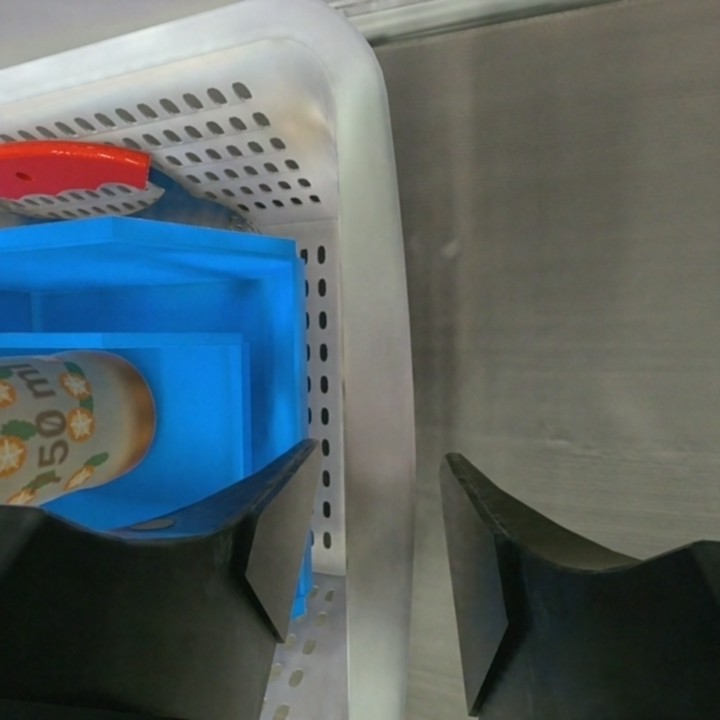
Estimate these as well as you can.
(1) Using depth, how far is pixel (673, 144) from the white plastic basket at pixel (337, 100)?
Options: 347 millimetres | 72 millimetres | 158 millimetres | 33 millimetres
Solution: 158 millimetres
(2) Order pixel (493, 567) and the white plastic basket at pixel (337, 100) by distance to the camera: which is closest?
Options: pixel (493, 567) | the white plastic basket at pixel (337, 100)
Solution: pixel (493, 567)
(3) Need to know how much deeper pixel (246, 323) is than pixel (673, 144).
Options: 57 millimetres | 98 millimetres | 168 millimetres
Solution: 57 millimetres
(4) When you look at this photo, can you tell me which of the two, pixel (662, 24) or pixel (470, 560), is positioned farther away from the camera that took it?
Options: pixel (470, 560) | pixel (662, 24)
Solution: pixel (662, 24)
